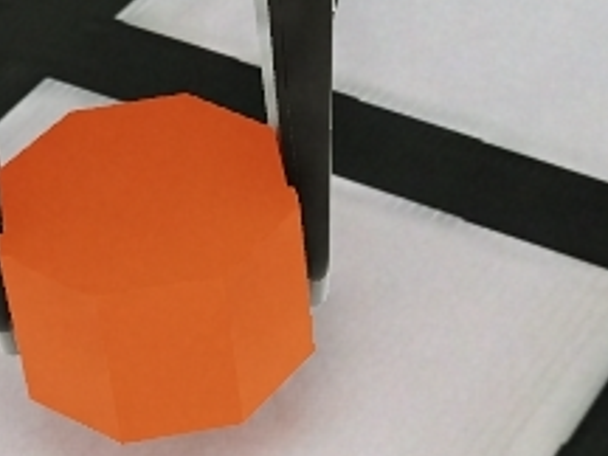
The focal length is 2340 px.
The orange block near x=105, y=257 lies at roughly 22.3 cm from the camera.
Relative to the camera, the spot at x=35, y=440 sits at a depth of 24.9 cm.
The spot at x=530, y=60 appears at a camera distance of 29.6 cm.
